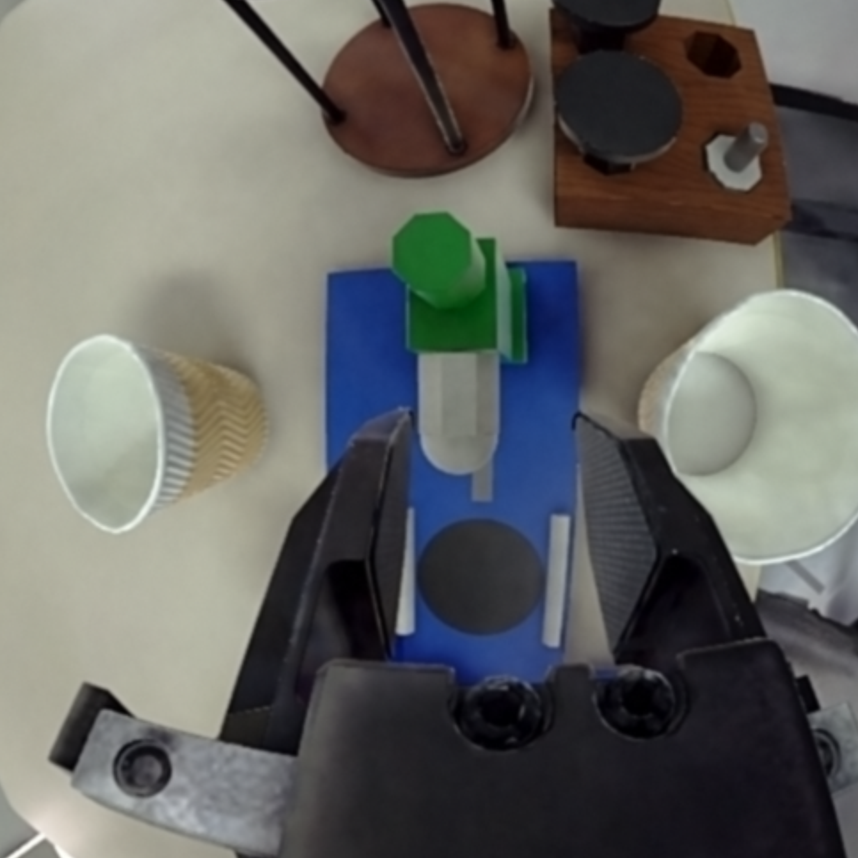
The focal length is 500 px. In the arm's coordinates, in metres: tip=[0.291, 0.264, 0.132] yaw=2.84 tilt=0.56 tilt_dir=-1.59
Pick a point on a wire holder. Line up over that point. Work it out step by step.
Wire holder: at (471, 66)
Where the gripper would land: (521, 401)
Error right in the picture: about -0.017 m
Error up in the picture: about 0.156 m
Picture right, in the arm's axes = (cos(yaw), sin(yaw)) = (cos(2.84), sin(2.84)) = (-0.955, 0.297)
Picture up, in the arm's axes = (-sin(yaw), cos(yaw)) = (-0.297, -0.955)
Move = error right * picture right + error up * picture up = -0.017 * (-0.955, 0.297) + 0.156 * (-0.297, -0.955) = (-0.030, -0.154) m
New position = tip + move = (0.291, 0.264) + (-0.030, -0.154) = (0.261, 0.110) m
Distance to move = sqrt((-0.030)^2 + (-0.154)^2) = 0.157 m
Already lined up (within 0.02 m)? 0.157 >= 0.02, so no
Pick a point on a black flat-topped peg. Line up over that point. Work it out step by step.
Black flat-topped peg: at (631, 4)
Where the gripper would land: (521, 401)
Error right in the picture: about 0.047 m
Error up in the picture: about 0.135 m
Picture right, in the arm's axes = (cos(yaw), sin(yaw)) = (cos(2.84), sin(2.84)) = (-0.955, 0.297)
Picture up, in the arm's axes = (-sin(yaw), cos(yaw)) = (-0.297, -0.955)
Move = error right * picture right + error up * picture up = 0.047 * (-0.955, 0.297) + 0.135 * (-0.297, -0.955) = (-0.085, -0.115) m
New position = tip + move = (0.291, 0.264) + (-0.085, -0.115) = (0.206, 0.149) m
Distance to move = sqrt((-0.085)^2 + (-0.115)^2) = 0.143 m
Already lined up (within 0.02 m)? 0.143 >= 0.02, so no
